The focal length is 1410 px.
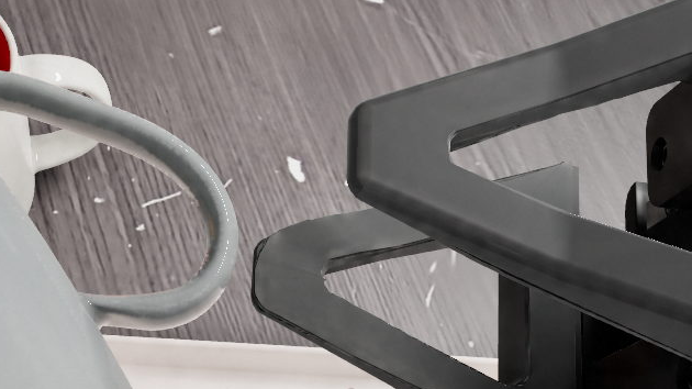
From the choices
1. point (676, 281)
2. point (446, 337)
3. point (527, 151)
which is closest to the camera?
point (676, 281)

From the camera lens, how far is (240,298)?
1.785 feet

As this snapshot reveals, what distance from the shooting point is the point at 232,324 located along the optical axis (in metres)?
0.537

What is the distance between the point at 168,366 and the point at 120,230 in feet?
0.228

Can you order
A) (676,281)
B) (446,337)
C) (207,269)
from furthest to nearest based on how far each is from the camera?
(446,337)
(207,269)
(676,281)

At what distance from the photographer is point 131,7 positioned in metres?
0.627

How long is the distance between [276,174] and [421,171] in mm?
373

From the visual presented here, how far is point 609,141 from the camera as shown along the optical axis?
606 millimetres

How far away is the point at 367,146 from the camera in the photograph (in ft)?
0.688

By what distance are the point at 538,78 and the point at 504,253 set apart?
1.12 inches

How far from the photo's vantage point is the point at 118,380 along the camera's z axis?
9.45 inches

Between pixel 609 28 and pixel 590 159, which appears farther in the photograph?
pixel 590 159

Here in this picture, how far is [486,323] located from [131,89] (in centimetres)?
18.2

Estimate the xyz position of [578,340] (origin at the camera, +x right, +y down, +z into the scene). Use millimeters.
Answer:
(50, 31, 304)

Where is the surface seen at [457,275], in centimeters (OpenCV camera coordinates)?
(4.4, 3.2, 55.9)

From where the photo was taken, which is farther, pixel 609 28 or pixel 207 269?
pixel 207 269

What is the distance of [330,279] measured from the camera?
553mm

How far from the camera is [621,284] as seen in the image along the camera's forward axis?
20.5 cm

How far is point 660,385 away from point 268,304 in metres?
0.078

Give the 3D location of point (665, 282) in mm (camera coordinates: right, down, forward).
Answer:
(46, 13, 204)

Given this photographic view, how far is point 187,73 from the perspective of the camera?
0.608m

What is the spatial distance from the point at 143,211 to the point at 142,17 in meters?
0.105
